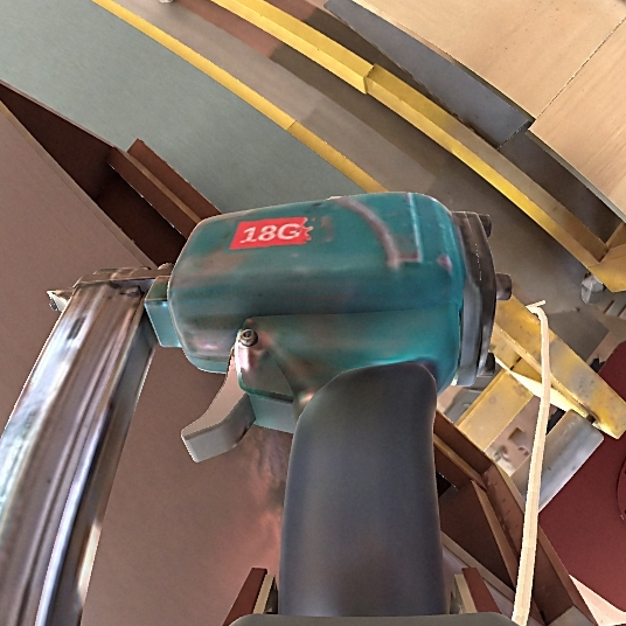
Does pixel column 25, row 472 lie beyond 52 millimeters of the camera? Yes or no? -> Yes
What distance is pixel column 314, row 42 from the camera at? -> 993 millimeters
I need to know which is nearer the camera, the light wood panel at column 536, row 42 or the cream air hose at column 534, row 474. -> The cream air hose
